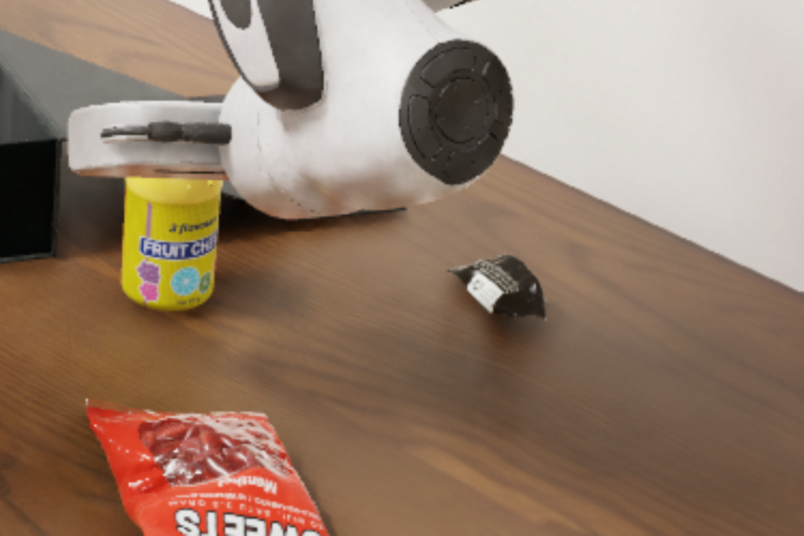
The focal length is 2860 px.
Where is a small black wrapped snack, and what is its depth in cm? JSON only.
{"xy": [494, 281], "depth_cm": 176.3}
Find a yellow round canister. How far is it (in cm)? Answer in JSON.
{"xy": [189, 221], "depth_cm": 170.0}
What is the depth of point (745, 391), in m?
1.692
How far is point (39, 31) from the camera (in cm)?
212.0
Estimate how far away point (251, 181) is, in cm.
150.7
